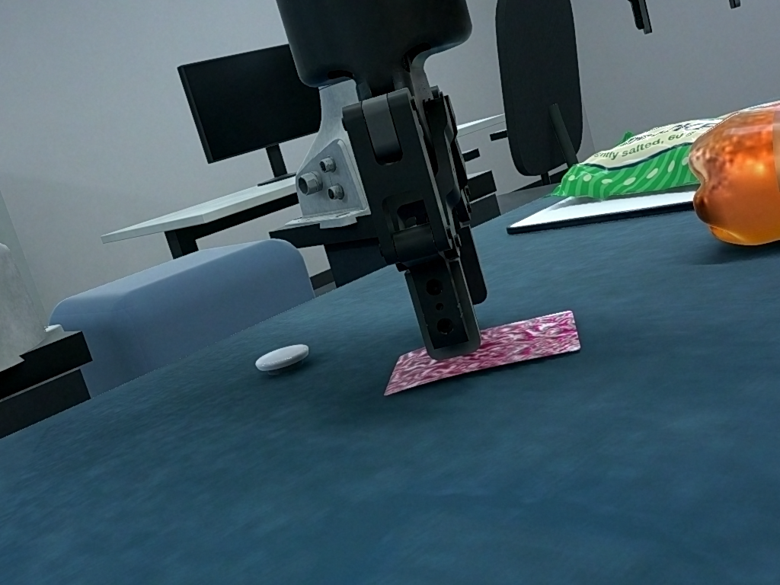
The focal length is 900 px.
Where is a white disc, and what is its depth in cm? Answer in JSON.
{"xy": [297, 353], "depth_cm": 46.8}
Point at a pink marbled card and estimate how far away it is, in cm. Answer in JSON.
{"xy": [496, 343], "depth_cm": 40.0}
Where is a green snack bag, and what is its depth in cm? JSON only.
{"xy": [633, 167], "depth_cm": 65.5}
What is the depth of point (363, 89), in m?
0.344
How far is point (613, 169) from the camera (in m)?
0.669
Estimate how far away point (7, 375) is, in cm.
64.2
